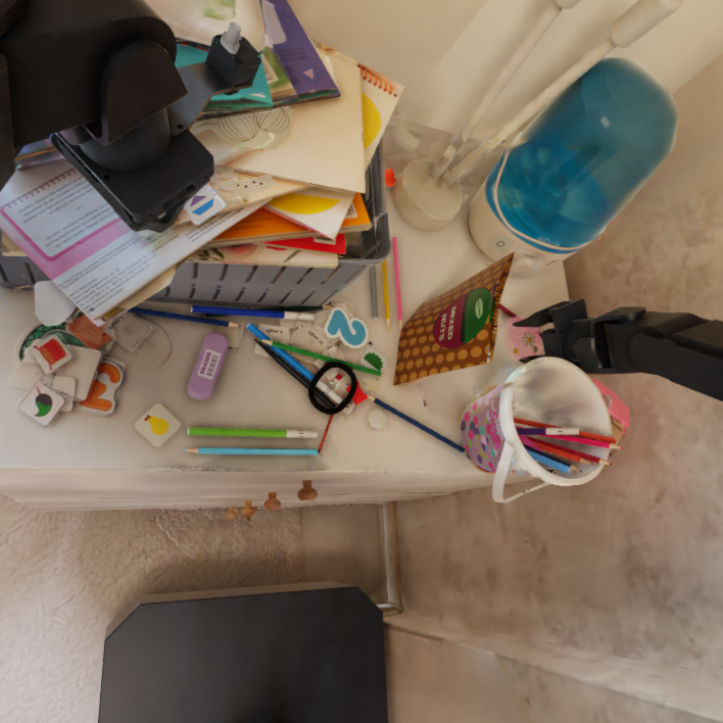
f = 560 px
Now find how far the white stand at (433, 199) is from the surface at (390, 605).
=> Somewhere around 117.2 cm.
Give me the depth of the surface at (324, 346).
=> The surface at (324, 346) sits about 73.6 cm away.
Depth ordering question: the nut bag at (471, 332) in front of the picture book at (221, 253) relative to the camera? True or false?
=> False.
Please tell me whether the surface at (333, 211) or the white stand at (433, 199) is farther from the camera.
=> The white stand at (433, 199), I'd say.
